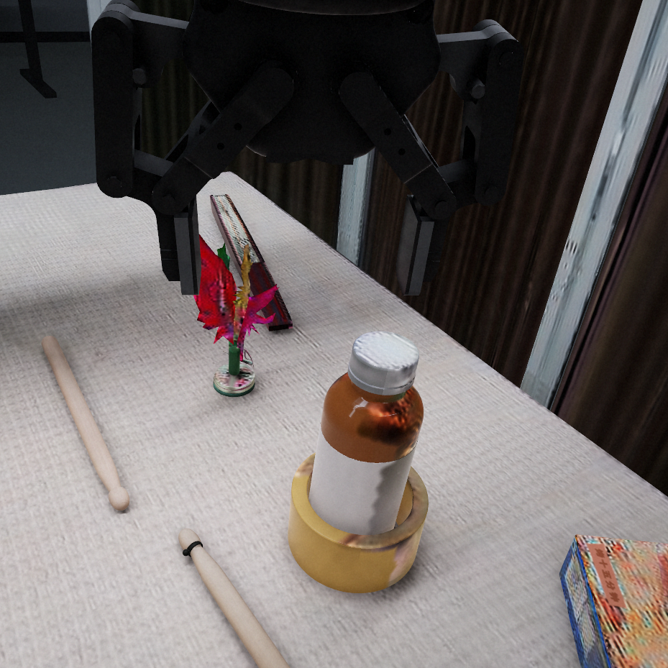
* **the wooden drumstick located at (237,611) depth (from camera) (centimeters):** 40
* **the yellow tape roll located at (377,553) depth estimate (centimeters):** 41
* **closest between point (128,490) and point (587,365):** point (128,490)
* **distance from camera to point (601,603) (centimeters):** 39
* **point-to-point distance point (587,365)–point (523,102) (centimeters):** 31
* **viewer distance to point (389,623) (centimeters):** 41
